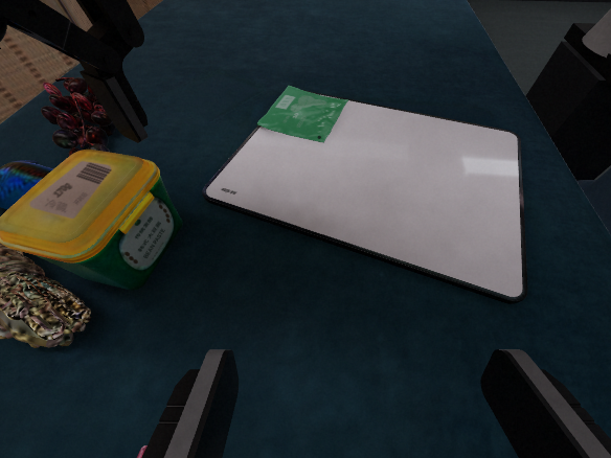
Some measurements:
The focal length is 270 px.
The real-world distance between the green tub near (126, 262) and the white board near (456, 175) is approximately 30cm.
The z-distance from the camera to the green tub near (126, 262) is 19cm.
The actual distance between the surface at (338, 112) and the green packet near (287, 116) is close to 7cm.
The estimated depth of the surface at (293, 186) from the camera is 27cm.
From the viewpoint of this photo, the surface at (112, 178) is 18cm away.
Between the green packet near (287, 116) and the white board near (456, 175), the nearer to the camera turns out to be the white board.
The surface at (8, 197) is at a depth of 26cm.
